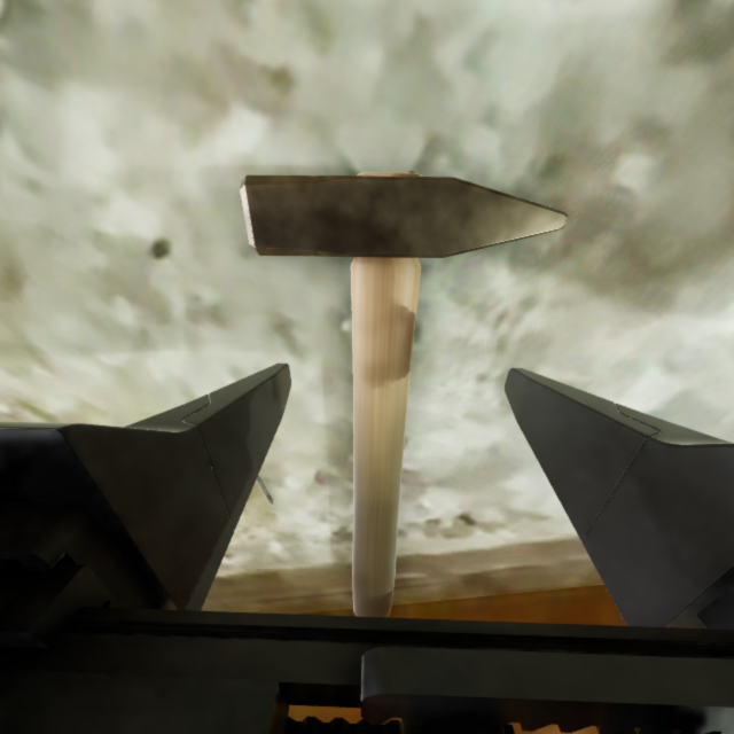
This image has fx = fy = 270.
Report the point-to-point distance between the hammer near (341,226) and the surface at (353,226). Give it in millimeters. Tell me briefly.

I get 4 millimetres.

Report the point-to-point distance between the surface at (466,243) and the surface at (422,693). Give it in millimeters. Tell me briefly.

I get 102 millimetres.

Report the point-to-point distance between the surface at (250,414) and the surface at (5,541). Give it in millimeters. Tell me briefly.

I get 46 millimetres.

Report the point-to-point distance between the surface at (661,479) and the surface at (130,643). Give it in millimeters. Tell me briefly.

I get 94 millimetres.

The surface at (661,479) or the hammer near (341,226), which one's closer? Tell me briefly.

Going with the surface at (661,479).

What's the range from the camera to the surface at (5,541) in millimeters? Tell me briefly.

Roughly 37 millimetres from the viewpoint.

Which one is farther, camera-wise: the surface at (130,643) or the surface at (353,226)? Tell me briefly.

Farther: the surface at (353,226)

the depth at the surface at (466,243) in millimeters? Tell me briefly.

I'd estimate 92 millimetres.

